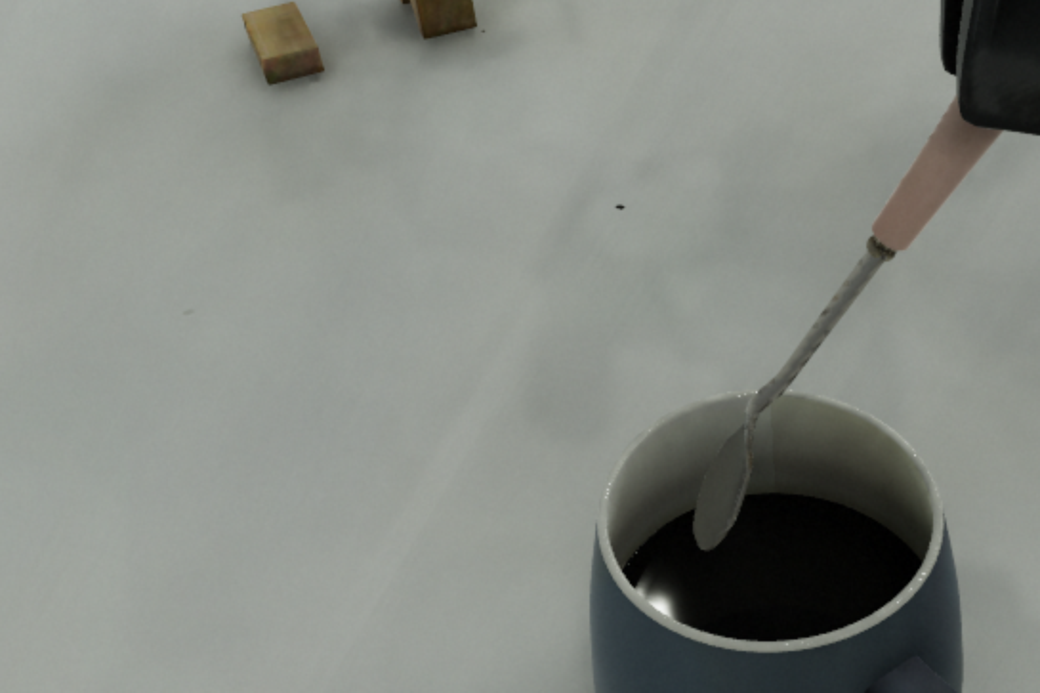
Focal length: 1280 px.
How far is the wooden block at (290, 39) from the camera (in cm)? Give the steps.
Actual size ~ 3.0 cm
Opposite edges: (253, 50), (311, 34)
Size in the image = sqrt((311 - 253)**2 + (50 - 34)**2) = 60 px
Distance = focal length * actual size / size in the image = 1280 * 3.0 / 60 = 64.0 cm
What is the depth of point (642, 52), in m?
0.655
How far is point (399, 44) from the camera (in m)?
0.680
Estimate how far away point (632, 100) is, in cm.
61.7
